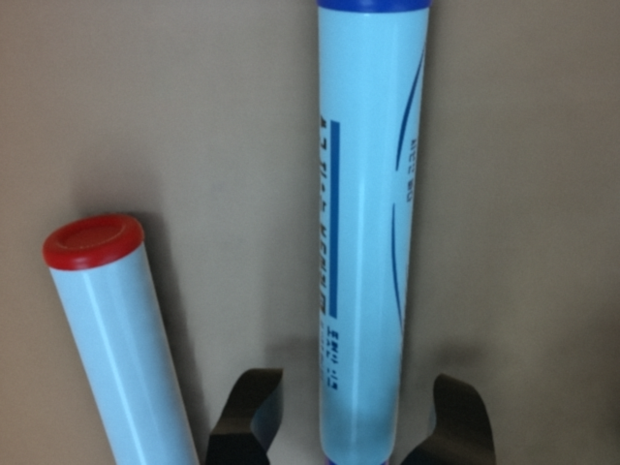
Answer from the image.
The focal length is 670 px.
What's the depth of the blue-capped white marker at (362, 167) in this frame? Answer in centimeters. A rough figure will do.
11 centimeters.
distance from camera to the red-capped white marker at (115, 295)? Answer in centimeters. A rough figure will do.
13 centimeters.
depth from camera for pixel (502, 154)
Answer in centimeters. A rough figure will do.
13 centimeters.
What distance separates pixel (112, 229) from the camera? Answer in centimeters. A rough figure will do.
14 centimeters.
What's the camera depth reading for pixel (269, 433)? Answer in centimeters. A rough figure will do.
14 centimeters.
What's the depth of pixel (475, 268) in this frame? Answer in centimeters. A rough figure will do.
14 centimeters.
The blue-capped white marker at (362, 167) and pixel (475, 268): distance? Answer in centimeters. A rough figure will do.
4 centimeters.
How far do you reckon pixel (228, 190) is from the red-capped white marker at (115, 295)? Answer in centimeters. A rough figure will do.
3 centimeters.
